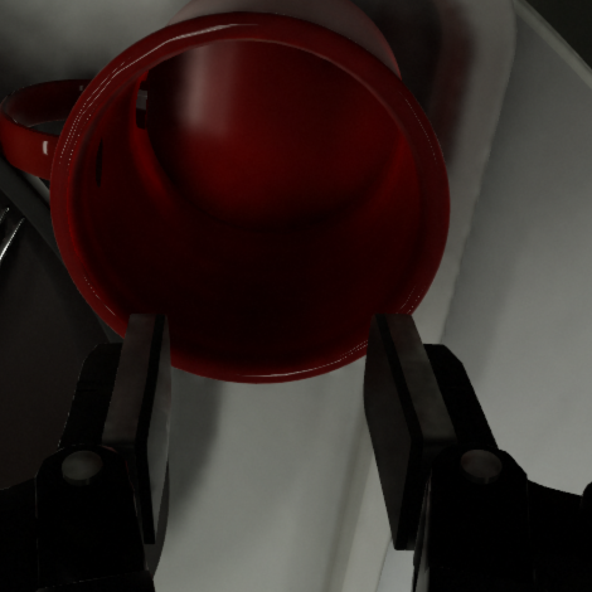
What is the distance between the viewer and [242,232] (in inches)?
10.73

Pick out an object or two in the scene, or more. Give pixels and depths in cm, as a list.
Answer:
- red cup [243, 150]: 26.2 cm

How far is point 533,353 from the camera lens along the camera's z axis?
30.3 cm

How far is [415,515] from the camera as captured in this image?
126mm

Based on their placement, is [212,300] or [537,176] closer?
[212,300]

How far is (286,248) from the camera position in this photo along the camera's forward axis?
26.4 centimetres

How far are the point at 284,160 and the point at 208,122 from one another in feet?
0.086

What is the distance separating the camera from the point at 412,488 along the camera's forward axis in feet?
0.404

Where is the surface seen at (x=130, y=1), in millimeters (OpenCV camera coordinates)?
(-48, -86, 243)

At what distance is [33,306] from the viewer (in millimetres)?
293

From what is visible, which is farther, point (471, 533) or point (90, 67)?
point (90, 67)

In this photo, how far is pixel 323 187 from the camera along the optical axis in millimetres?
267

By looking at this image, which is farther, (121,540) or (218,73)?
(218,73)

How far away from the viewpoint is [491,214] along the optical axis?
0.277 meters

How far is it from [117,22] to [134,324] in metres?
0.137

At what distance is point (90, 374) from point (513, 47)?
14.5 cm

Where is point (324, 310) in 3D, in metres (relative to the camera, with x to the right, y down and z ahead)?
(0.007, 0.004, 0.225)
